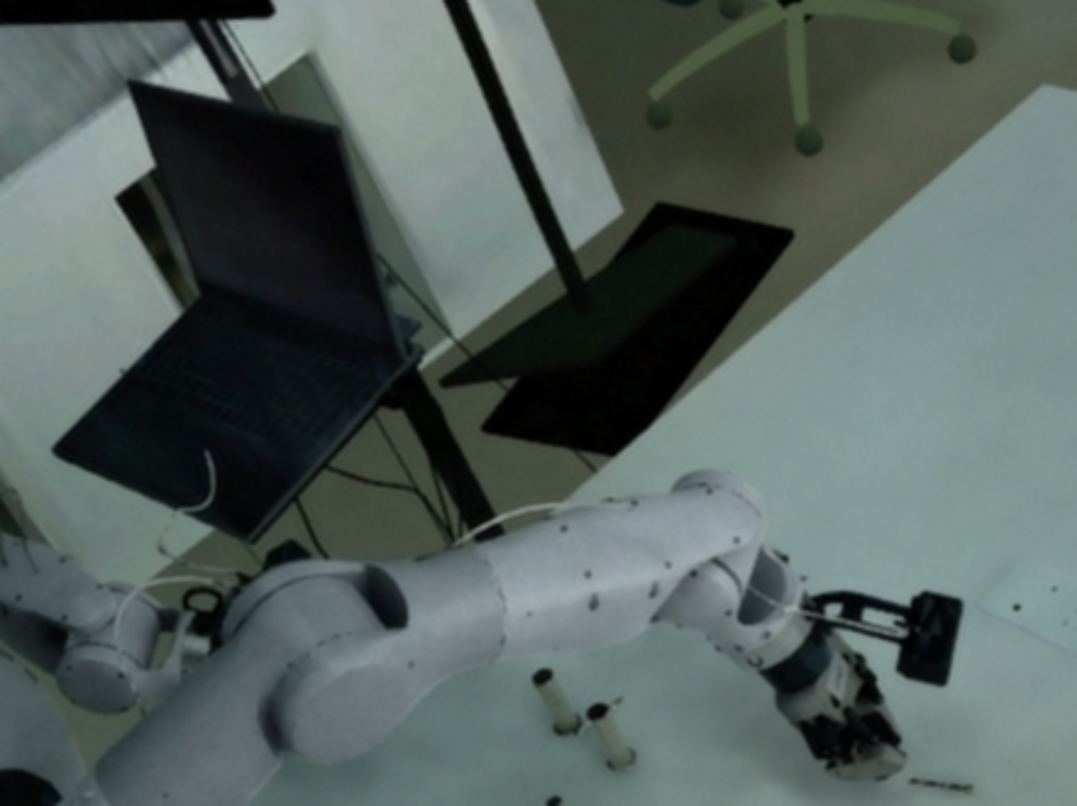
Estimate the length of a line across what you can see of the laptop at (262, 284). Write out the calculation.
Actual span ~ 39.1 cm
Edge pixels: (212, 527), (297, 117)
Span in pixels = sqrt((297 - 212)**2 + (527 - 117)**2) = 419 px
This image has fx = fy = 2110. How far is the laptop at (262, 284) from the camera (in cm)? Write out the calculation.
Distance = focal length * actual span / span in pixels = 2110 * 39.1 / 419 = 196.9 cm
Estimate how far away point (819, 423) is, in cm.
202.6
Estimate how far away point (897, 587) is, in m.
1.830
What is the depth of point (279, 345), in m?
2.155
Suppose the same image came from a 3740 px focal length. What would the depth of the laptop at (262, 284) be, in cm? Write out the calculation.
Distance = focal length * actual span / span in pixels = 3740 * 39.1 / 419 = 349.0 cm
